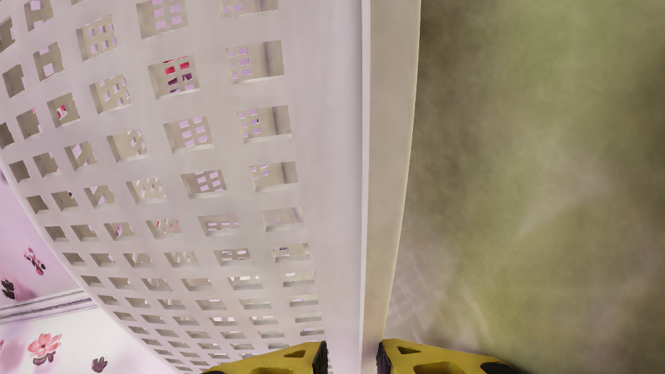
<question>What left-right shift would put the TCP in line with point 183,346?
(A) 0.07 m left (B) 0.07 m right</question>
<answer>(A)</answer>
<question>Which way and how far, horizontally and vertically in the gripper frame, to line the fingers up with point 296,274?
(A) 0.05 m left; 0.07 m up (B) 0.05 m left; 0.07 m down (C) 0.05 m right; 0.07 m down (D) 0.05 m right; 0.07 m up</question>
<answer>(B)</answer>
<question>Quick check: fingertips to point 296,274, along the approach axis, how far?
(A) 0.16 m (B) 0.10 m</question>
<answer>(A)</answer>
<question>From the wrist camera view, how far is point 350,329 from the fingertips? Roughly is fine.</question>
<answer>0.01 m</answer>
